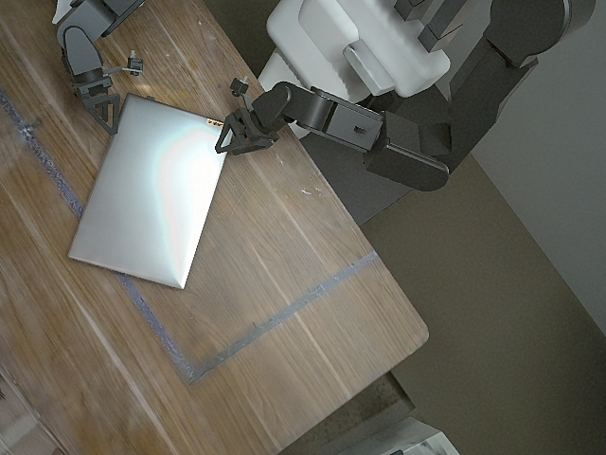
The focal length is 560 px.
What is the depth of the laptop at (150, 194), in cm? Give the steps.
True size ≈ 36.5 cm
Opposite edges: (125, 273), (178, 107)
Size in the image = sqrt((178 - 125)^2 + (273 - 107)^2) = 174 px
Depth = focal length * true size / size in the image = 560 * 36.5 / 174 = 117.5 cm
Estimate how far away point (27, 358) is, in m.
1.086
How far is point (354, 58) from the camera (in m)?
1.290
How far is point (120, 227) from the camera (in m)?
1.134
